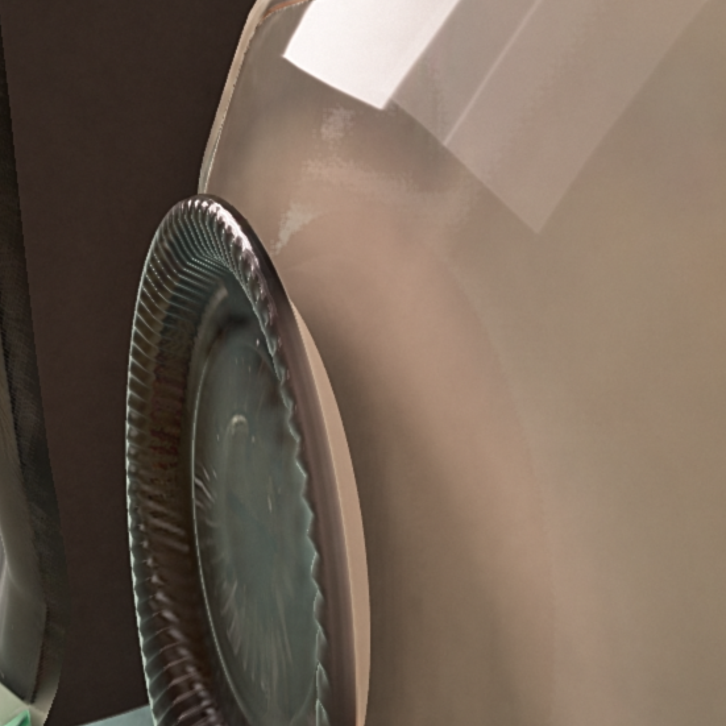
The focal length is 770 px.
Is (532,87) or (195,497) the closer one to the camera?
(532,87)

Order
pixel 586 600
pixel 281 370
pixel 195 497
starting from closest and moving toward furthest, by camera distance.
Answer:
1. pixel 586 600
2. pixel 281 370
3. pixel 195 497

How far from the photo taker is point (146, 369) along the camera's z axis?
10.51 inches

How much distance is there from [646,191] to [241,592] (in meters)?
0.17

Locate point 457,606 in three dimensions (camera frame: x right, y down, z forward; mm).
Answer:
(17, 42, 143)

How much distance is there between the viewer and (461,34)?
0.444 feet

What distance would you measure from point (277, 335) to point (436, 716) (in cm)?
7.6

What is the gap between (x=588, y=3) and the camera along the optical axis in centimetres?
11.0

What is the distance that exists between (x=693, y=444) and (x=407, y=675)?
0.09 meters

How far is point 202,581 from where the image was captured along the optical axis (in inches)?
10.25

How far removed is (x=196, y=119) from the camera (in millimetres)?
345

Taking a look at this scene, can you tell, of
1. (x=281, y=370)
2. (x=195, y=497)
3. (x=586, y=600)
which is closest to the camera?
(x=586, y=600)

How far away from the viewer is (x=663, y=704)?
0.10 metres

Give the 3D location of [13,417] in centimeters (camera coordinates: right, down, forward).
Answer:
(-18.4, 2.7, 40.5)

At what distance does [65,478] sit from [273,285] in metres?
0.33

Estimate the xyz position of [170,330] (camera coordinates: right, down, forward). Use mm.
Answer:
(-65, -12, 255)

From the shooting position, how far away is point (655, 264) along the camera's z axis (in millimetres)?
101

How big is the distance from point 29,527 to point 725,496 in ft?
1.43

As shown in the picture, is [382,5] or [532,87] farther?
[382,5]

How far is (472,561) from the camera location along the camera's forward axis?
0.14 m

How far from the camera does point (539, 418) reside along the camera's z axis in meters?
0.12

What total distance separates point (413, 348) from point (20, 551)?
40.0 centimetres

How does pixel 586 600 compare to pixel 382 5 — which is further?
pixel 382 5
